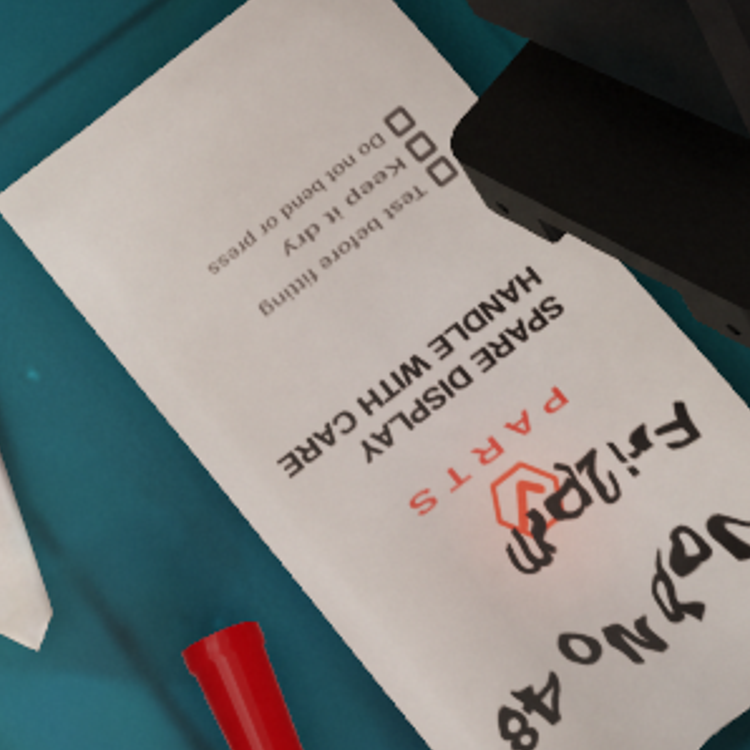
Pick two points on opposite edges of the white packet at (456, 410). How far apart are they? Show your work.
Real span ≈ 17.3 cm
Opposite edges: (173, 59), (715, 732)
Span in the image = √((715 − 173)² + (732 − 59)²) = 864 px
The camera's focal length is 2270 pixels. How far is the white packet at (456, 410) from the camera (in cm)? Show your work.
Distance = focal length × real span ÷ span in the image = 2270 × 17.3 ÷ 864 = 45.5 cm
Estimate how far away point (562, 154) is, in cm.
32.9
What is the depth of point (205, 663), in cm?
43.4
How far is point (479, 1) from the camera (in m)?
0.32
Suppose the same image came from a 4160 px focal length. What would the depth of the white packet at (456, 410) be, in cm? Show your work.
Distance = focal length × real span ÷ span in the image = 4160 × 17.3 ÷ 864 = 83.3 cm
